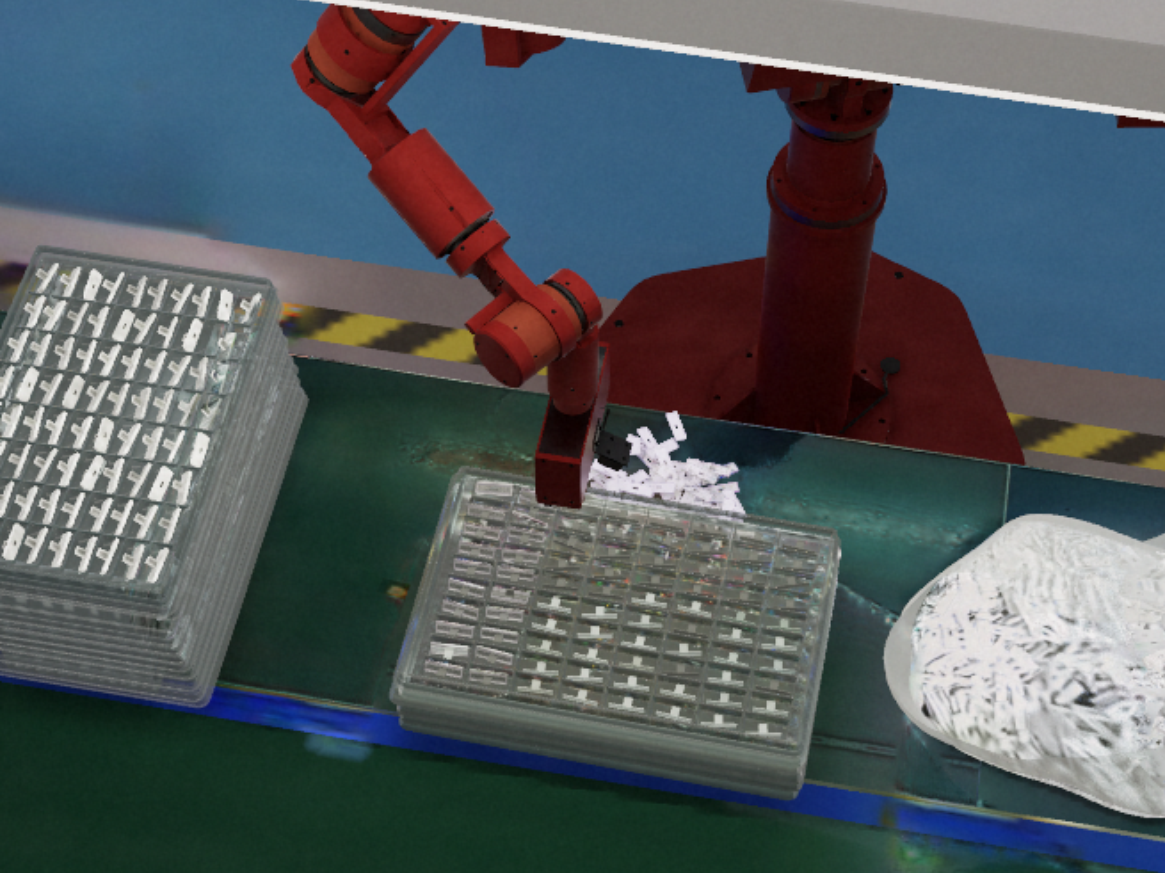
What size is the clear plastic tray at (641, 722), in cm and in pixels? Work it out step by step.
Physical span ≈ 38.7 cm
Edge pixels: (423, 575), (823, 645)
Span in the image = √((823 - 423)² + (645 - 575)²) = 406 px
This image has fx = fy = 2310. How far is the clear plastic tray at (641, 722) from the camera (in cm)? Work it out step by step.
Depth = focal length × physical span / span in the image = 2310 × 38.7 / 406 = 220.2 cm
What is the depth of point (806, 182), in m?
2.714
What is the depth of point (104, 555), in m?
2.109
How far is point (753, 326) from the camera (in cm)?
324.8
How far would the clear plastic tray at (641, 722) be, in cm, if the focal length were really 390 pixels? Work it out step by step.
Depth = focal length × physical span / span in the image = 390 × 38.7 / 406 = 37.2 cm
